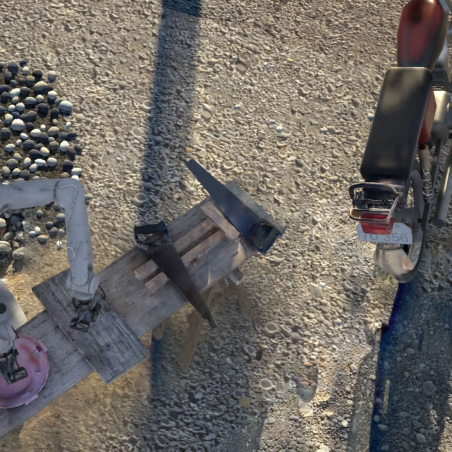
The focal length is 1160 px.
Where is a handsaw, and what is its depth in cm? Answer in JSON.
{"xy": [187, 288], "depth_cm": 447.3}
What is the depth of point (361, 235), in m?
5.014
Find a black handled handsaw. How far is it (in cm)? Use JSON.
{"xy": [215, 188], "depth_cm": 475.1}
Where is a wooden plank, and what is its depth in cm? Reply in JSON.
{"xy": [222, 222], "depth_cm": 463.4}
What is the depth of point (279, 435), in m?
4.999
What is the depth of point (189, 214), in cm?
467.9
